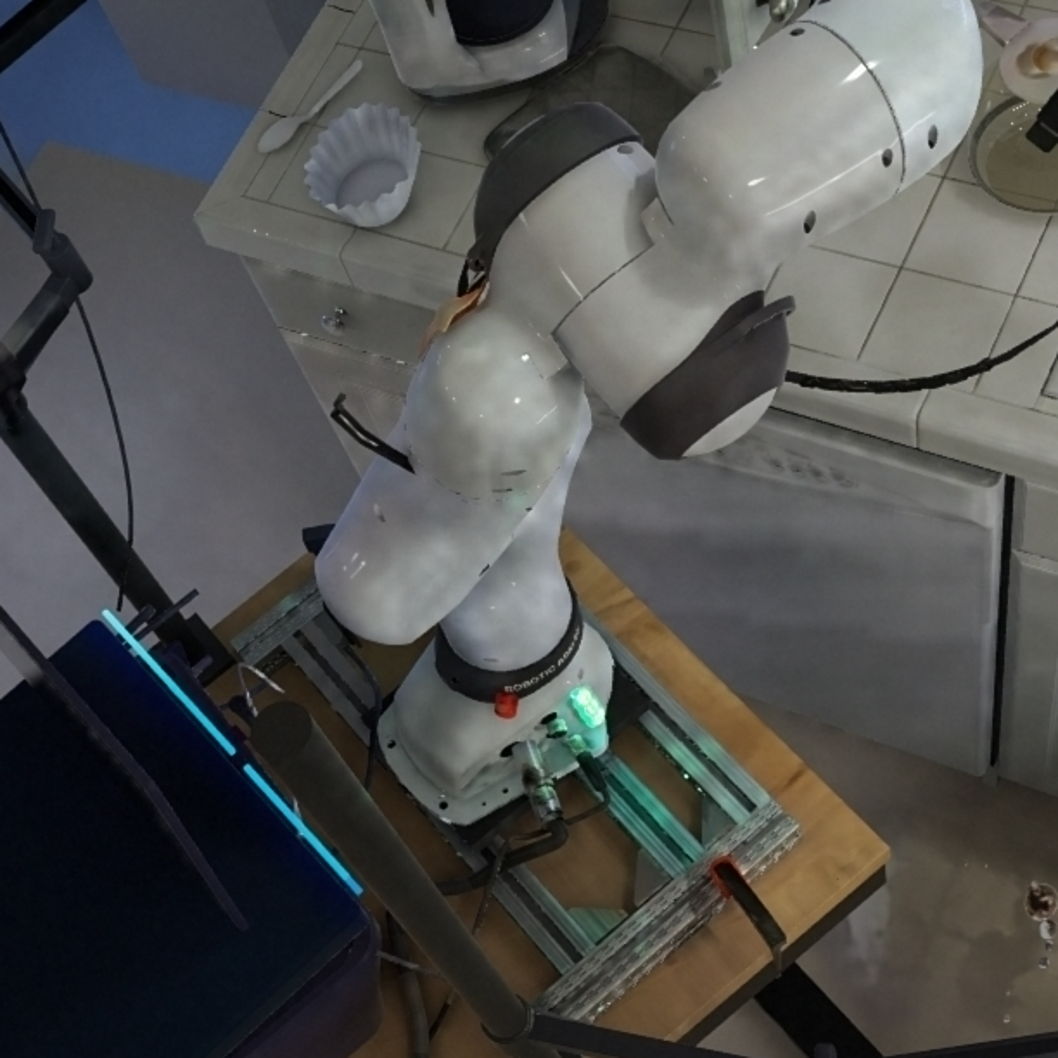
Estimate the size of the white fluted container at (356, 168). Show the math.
Actual size ~ 12.8 cm
Edges: (344, 219), (383, 102)
Apparent size = sqrt((383 - 344)**2 + (219 - 102)**2) = 123 px
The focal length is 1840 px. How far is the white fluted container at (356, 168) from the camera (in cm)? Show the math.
Distance from the camera = focal length * actual size / apparent size = 1840 * 12.8 / 123 = 191.5 cm
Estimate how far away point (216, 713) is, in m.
1.55
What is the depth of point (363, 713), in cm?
172.1
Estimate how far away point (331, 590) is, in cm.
132.8
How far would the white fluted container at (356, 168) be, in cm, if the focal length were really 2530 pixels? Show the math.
Distance from the camera = focal length * actual size / apparent size = 2530 * 12.8 / 123 = 263.3 cm
